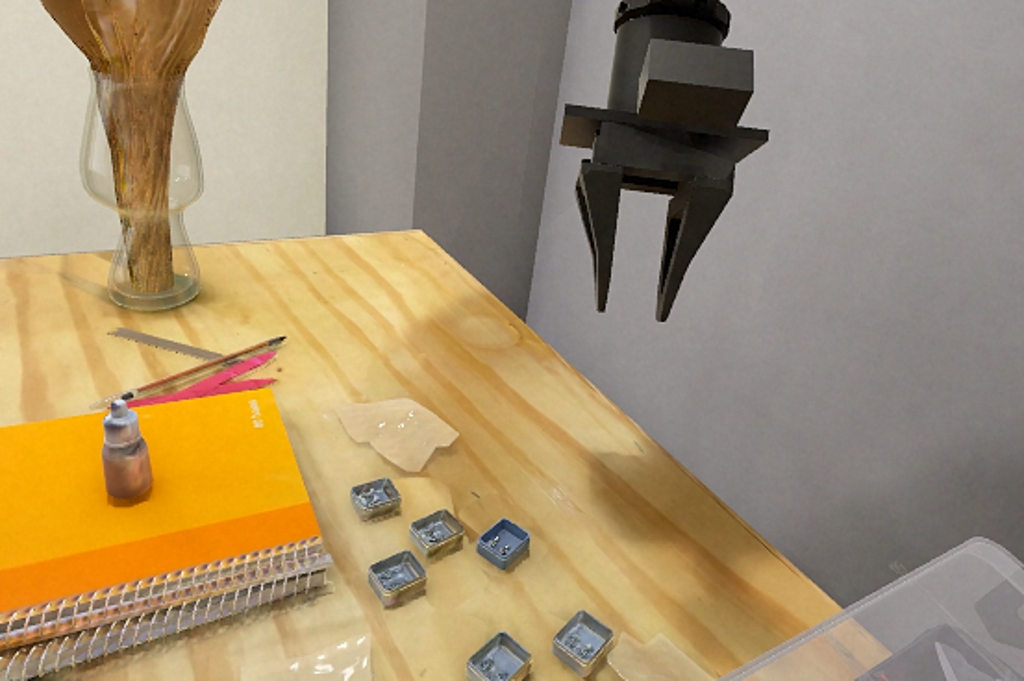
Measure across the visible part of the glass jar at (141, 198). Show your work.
Actual size ~ 18.8 cm
Edges: (141, 76), (141, 309)
Size in the image = 309 - 76 = 233 px
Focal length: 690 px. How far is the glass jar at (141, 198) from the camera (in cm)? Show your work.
Depth = focal length * actual size / size in the image = 690 * 18.8 / 233 = 55.7 cm
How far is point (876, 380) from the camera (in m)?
1.345
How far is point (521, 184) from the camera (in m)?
2.290
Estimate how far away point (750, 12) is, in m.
1.521
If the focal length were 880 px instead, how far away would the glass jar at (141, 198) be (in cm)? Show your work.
Depth = focal length * actual size / size in the image = 880 * 18.8 / 233 = 71.0 cm
